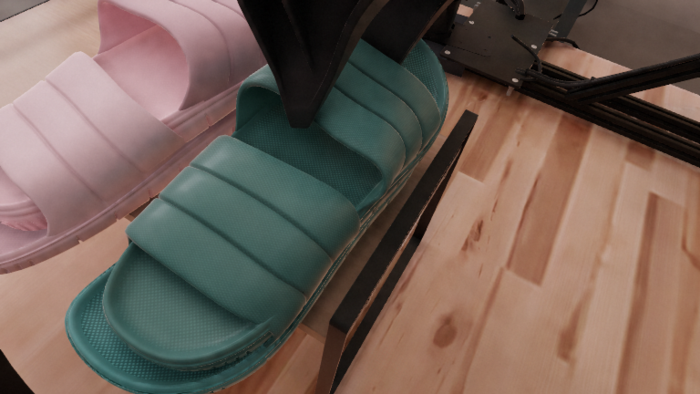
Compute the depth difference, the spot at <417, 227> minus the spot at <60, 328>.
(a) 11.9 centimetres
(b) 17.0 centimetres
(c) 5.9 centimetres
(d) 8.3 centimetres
d
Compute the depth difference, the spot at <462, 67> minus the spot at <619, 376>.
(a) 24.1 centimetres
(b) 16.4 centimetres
a
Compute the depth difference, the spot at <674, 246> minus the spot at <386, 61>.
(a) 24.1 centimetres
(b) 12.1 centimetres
a
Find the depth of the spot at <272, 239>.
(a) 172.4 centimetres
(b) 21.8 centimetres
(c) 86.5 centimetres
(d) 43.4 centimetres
b
